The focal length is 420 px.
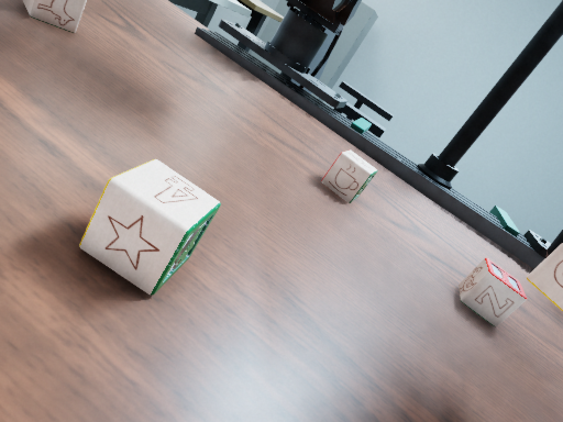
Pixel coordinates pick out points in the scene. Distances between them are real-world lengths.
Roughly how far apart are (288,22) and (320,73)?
121.8 centimetres

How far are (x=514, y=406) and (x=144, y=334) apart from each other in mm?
199

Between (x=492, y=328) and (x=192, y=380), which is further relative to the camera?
(x=492, y=328)

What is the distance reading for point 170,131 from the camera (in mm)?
262

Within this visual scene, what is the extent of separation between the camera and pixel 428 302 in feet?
0.872

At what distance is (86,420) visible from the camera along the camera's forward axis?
9.9cm

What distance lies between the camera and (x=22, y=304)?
114 millimetres

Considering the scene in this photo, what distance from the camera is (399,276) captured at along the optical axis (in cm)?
27.5

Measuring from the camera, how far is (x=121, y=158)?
0.667 feet

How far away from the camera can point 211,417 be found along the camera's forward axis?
11.8cm

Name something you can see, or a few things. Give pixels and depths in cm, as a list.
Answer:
- white block (146, 221): 13.1 cm

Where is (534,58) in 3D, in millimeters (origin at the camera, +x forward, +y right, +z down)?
(487, 297, -179)

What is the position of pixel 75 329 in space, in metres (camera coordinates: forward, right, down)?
(0.117, -0.058, 0.033)

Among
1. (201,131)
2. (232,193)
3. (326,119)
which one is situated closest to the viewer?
(232,193)

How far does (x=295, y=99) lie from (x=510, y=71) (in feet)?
0.863

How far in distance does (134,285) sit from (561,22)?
0.547m

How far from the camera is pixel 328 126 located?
0.545m

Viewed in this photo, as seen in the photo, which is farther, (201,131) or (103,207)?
(201,131)
